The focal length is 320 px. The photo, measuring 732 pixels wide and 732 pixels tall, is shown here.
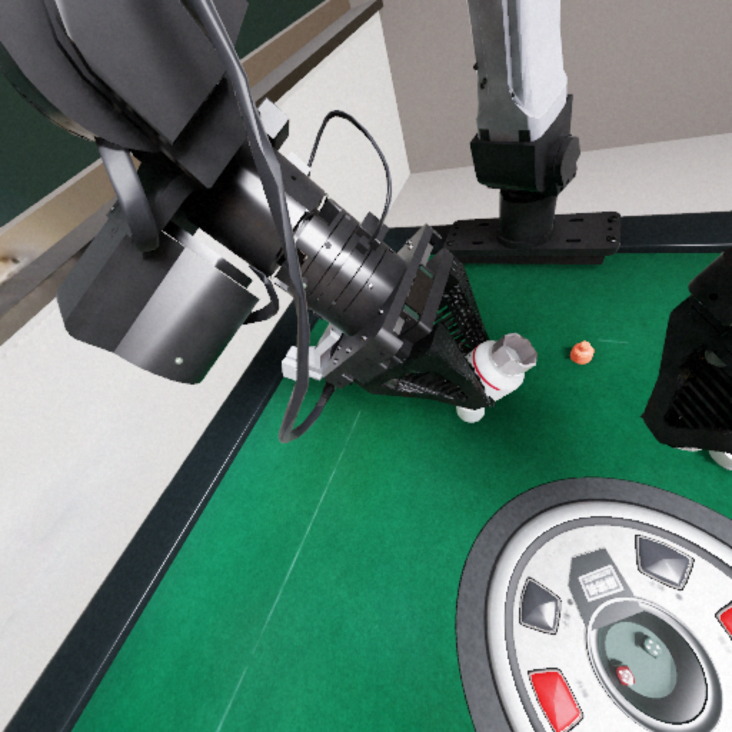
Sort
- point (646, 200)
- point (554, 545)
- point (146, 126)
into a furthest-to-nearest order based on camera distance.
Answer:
point (646, 200) > point (554, 545) > point (146, 126)

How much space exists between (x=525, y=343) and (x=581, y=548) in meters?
0.17

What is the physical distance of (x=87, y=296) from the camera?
0.13m

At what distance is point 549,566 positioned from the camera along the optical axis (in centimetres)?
24.3

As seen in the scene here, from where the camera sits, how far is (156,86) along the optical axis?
95 millimetres

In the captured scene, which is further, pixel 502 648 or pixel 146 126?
pixel 502 648

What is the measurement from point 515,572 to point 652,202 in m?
1.85

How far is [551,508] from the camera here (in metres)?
0.26

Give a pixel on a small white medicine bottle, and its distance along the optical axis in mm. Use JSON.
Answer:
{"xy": [488, 362], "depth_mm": 197}

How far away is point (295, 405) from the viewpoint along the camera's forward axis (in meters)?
0.14

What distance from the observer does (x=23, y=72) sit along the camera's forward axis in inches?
3.40

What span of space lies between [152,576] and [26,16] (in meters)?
0.41

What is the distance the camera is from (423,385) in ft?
0.69

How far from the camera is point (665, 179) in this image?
4.787 ft

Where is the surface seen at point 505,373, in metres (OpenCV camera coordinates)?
(0.084, 0.005, 0.192)

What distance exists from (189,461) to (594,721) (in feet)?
1.40

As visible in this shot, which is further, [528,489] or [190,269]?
[528,489]

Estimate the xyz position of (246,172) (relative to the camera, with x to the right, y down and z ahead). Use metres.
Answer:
(-0.054, -0.088, 0.146)
